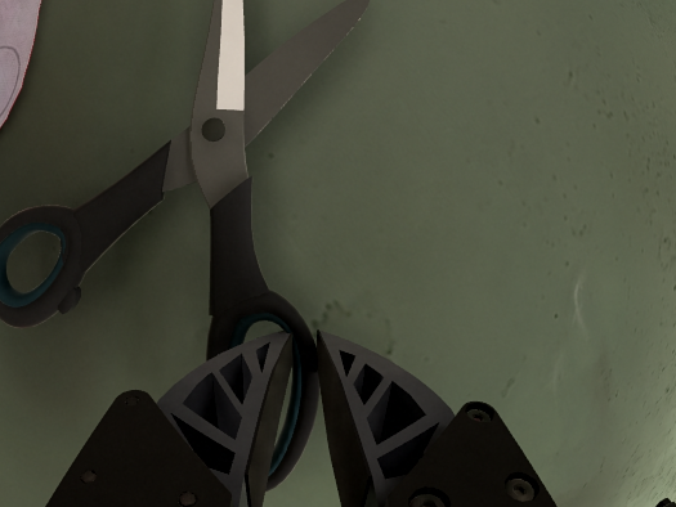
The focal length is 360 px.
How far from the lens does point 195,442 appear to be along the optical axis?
5.9 cm

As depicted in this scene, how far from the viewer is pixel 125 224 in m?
0.106

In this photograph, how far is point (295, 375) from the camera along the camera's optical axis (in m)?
0.113

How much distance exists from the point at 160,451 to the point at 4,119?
0.196 metres

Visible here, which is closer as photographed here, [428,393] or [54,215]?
[428,393]

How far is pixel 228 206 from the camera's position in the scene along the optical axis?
0.347ft

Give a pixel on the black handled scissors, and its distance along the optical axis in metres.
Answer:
(224, 169), 0.107 metres

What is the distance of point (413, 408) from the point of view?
0.073 m

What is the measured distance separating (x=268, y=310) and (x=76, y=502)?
3.25 inches

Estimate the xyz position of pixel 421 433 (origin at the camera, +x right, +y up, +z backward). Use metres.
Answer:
(0.017, -0.035, -0.063)

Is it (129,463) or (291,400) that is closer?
(129,463)

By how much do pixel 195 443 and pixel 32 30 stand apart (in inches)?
8.59

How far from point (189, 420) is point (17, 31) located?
22.5cm

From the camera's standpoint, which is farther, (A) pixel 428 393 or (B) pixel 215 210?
(B) pixel 215 210

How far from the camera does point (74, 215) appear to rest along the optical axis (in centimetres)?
10.1

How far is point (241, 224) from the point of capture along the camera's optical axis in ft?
0.350

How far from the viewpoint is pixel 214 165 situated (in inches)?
4.20

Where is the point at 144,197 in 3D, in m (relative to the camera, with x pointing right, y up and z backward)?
(-0.063, 0.019, -0.105)
